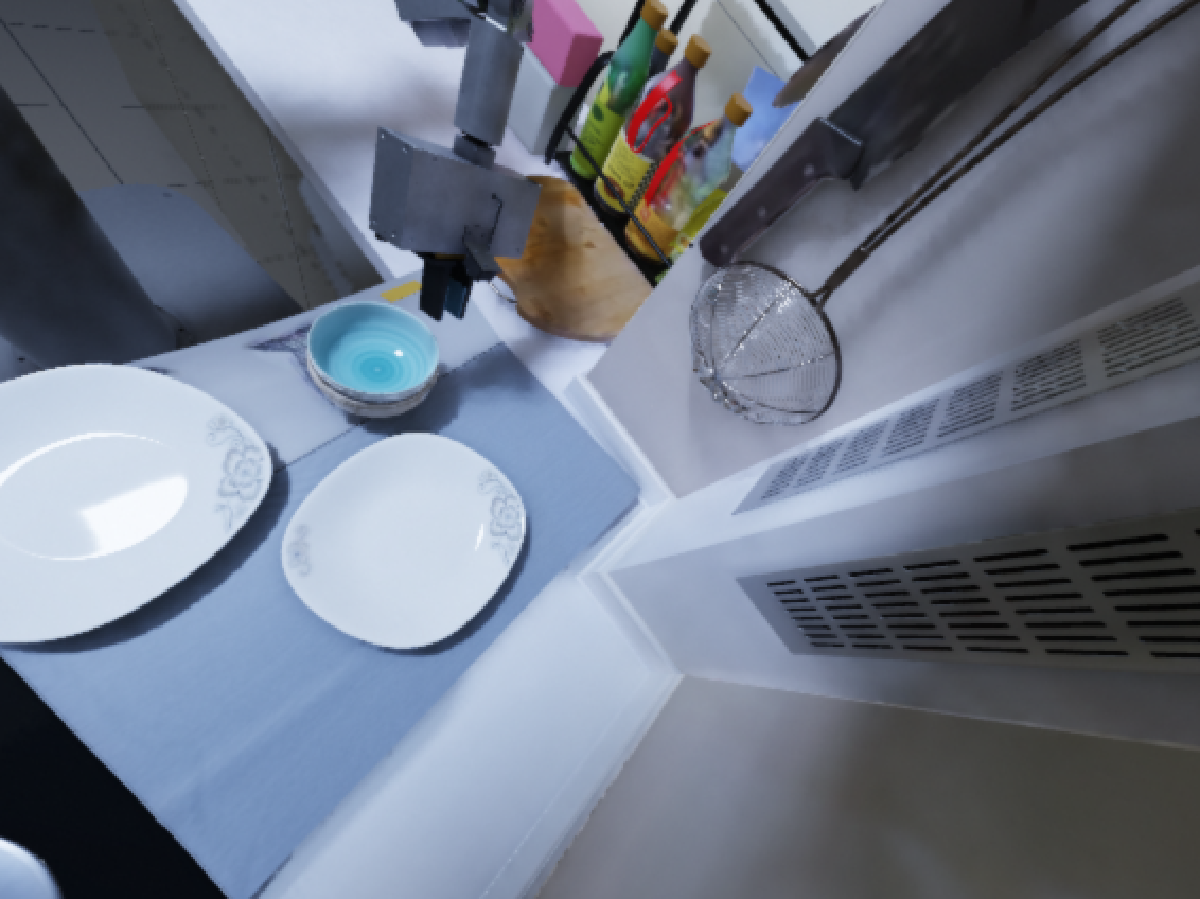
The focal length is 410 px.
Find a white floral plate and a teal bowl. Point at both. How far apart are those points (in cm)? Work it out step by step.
White floral plate: pixel (87, 448), depth: about 36.4 cm
Teal bowl: pixel (372, 365), depth: about 48.6 cm
Offset across the image: about 18.9 cm
Depth offset = 48.6 - 36.4 = 12.2 cm
Straight-line distance = sqrt(offset across the image^2 + depth offset^2) = sqrt(18.9^2 + 12.2^2) = 22.5 cm
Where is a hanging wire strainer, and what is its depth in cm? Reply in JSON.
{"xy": [830, 283], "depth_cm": 29.0}
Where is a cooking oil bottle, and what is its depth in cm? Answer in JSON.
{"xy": [709, 145], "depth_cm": 64.4}
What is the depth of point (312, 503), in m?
0.409
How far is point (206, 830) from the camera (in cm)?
31.7
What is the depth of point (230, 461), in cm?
40.0
